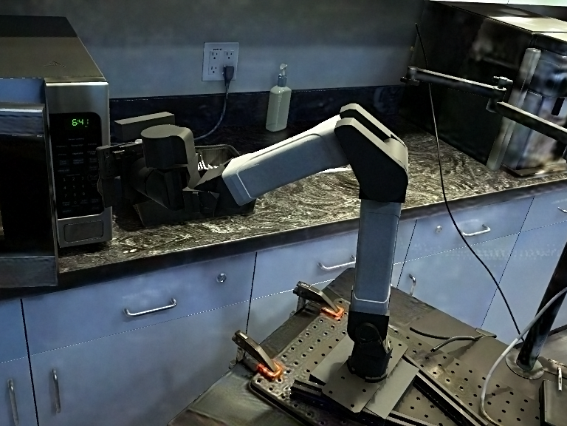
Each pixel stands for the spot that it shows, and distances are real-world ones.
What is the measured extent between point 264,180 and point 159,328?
60.4 centimetres

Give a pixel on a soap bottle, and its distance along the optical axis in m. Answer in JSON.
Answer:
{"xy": [280, 99], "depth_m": 1.708}

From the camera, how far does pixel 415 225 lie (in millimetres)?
1517

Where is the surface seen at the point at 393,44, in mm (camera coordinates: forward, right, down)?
(1924, 381, -581)

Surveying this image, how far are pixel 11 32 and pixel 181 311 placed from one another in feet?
2.221

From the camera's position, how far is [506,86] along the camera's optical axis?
1637mm

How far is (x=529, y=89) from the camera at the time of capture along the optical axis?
160.4cm

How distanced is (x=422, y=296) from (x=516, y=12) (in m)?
0.972

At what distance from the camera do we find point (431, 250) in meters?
1.616

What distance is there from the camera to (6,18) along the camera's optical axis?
1207mm

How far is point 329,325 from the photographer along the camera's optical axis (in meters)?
1.077

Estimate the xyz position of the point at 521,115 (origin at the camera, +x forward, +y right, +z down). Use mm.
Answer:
(1170, 500, -206)

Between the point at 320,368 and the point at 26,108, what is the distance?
0.616 meters

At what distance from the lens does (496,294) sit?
1950 mm

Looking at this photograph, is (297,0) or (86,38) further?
(297,0)

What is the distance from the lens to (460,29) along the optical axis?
175.3 cm

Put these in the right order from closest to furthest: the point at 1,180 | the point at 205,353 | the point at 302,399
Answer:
1. the point at 1,180
2. the point at 302,399
3. the point at 205,353

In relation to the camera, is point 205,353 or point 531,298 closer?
point 205,353
